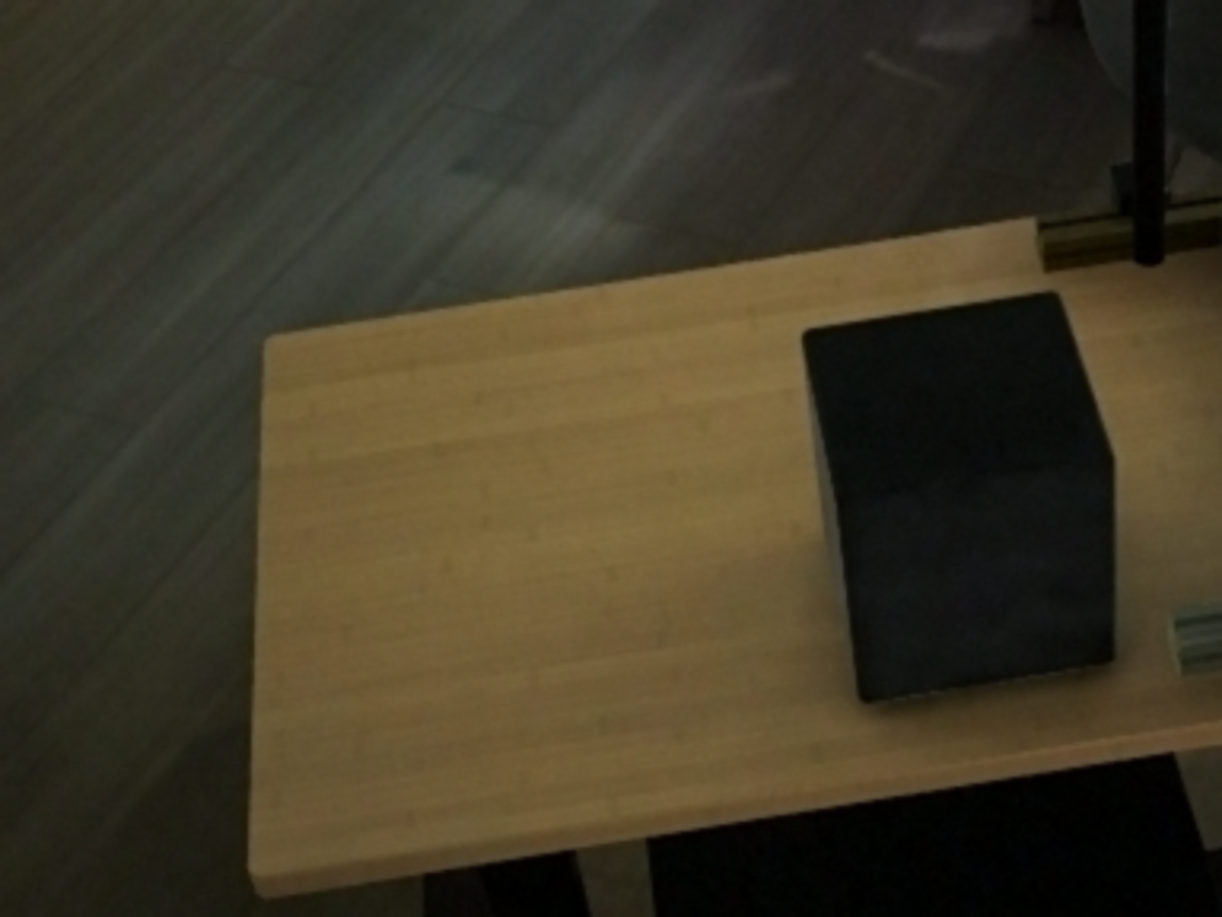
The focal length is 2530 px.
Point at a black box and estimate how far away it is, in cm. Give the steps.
Position in the image: (914, 409)
Endpoints: (939, 308), (1000, 681)
Apparent size = √((1000 - 939)² + (681 - 308)²) = 378 px
Actual size ≈ 26.9 cm
Distance from the camera = focal length × actual size / apparent size = 2530 × 26.9 / 378 = 180.0 cm
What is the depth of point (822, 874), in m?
2.295
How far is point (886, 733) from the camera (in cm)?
179.8
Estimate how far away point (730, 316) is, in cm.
215.2
